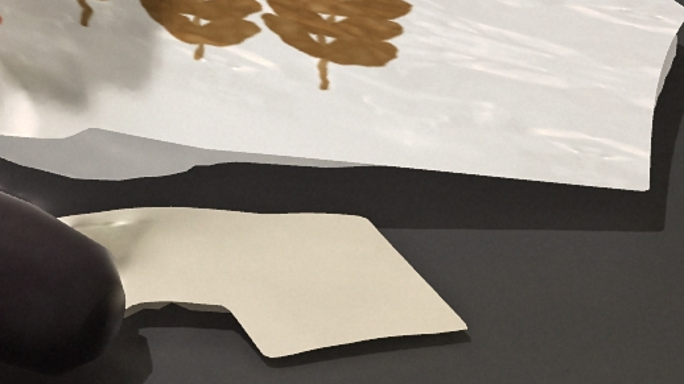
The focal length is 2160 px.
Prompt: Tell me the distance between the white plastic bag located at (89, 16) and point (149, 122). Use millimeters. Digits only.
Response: 60

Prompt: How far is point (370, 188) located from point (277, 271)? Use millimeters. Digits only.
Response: 94

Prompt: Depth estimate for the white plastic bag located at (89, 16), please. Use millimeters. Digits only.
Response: 990

